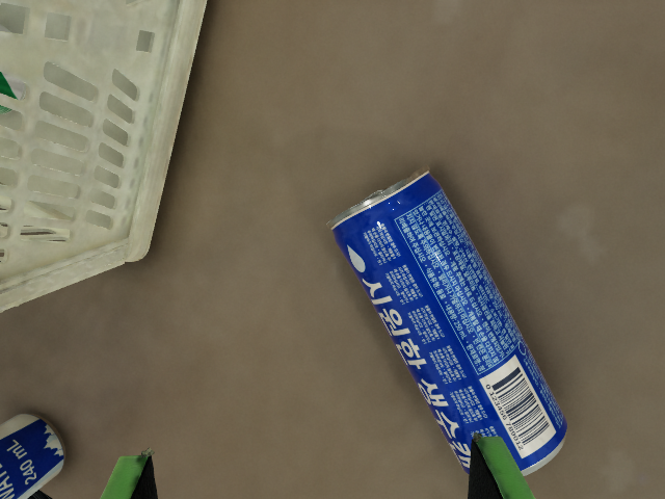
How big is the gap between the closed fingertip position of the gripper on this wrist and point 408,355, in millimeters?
85

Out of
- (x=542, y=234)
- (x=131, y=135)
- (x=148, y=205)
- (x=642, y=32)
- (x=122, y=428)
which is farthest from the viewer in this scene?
(x=122, y=428)

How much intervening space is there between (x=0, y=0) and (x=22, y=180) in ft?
0.226

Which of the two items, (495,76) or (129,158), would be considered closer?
(495,76)

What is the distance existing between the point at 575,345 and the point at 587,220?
0.197 feet

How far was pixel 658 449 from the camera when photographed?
0.256 meters

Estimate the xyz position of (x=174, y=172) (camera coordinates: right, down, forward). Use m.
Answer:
(-0.089, -0.044, 0.306)

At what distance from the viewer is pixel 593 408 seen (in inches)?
10.29

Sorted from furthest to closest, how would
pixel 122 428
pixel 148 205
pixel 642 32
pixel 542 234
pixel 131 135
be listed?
pixel 122 428 → pixel 148 205 → pixel 131 135 → pixel 542 234 → pixel 642 32

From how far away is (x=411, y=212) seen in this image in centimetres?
21.9

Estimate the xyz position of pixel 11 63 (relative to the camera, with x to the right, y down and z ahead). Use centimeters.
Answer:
(-11.3, -6.6, 19.2)

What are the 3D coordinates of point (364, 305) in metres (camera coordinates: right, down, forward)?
(0.017, 0.029, 0.287)

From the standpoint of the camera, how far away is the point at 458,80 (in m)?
0.246

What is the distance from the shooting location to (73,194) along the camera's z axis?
32.4cm

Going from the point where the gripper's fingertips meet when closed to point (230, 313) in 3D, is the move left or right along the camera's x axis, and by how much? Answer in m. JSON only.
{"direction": "left", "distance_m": 0.054}

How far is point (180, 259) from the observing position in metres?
0.319

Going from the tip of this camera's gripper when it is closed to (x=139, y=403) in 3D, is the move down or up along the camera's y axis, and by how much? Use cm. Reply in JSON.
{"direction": "down", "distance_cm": 4.3}

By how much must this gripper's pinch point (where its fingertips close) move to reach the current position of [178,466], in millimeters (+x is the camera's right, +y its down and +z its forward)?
(-97, 85, 199)

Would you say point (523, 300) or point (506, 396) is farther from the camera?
point (523, 300)

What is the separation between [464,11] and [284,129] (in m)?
0.101

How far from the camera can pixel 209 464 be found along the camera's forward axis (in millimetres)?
350

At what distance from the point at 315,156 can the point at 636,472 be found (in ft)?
0.722

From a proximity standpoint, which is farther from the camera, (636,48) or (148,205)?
(148,205)

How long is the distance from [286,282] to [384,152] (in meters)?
0.090

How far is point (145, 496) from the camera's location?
0.136m

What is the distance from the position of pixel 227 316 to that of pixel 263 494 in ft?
0.388

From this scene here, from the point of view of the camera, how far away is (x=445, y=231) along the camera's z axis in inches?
8.77
